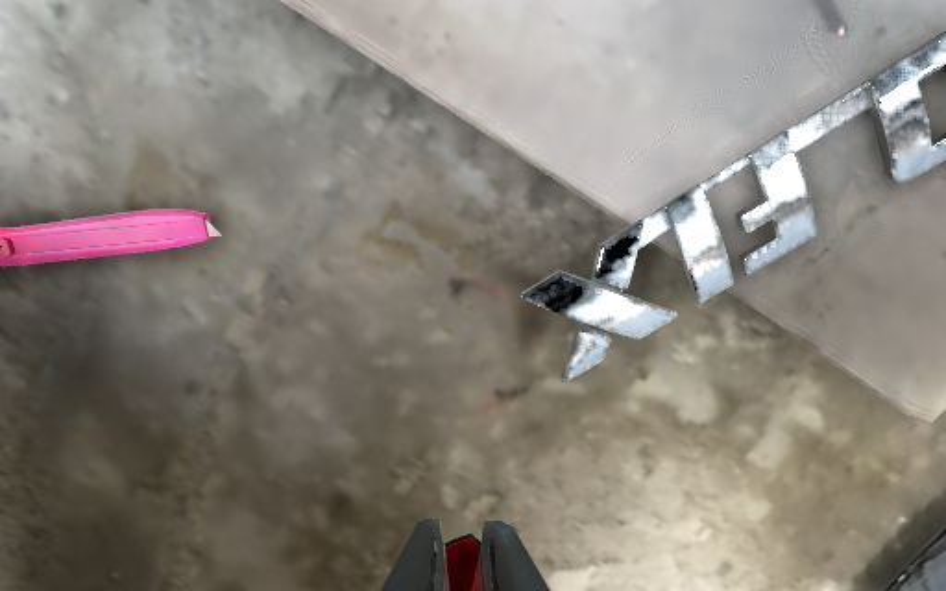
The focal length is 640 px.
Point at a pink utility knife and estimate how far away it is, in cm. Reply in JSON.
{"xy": [60, 241], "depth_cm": 24.0}
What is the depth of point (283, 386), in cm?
26.5
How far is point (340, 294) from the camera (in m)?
0.254
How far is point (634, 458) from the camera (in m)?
0.277
